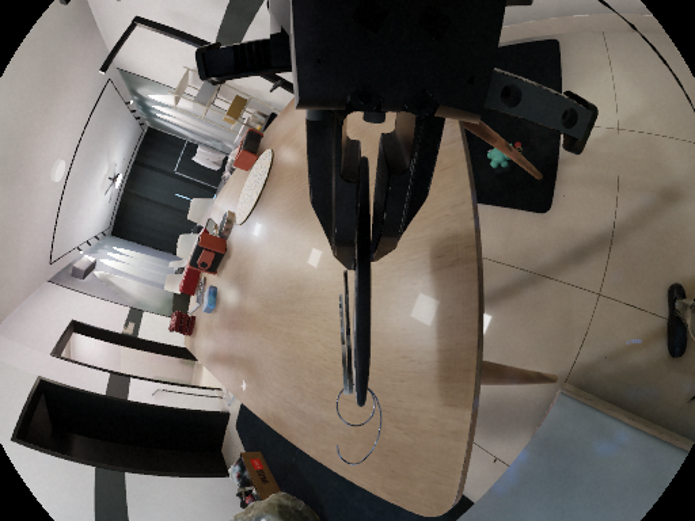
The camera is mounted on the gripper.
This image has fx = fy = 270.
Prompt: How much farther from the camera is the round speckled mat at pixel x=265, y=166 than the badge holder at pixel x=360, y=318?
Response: 48.2 cm.

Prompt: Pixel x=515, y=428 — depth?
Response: It's about 62.2 cm away.

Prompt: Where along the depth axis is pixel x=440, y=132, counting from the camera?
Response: Roughly 6.7 cm.

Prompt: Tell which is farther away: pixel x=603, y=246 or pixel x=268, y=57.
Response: Pixel x=603, y=246 is further away.

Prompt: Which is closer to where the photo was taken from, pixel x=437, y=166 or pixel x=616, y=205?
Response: Pixel x=437, y=166 is nearer the lens.

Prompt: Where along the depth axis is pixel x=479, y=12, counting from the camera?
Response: 2.6 cm from the camera.

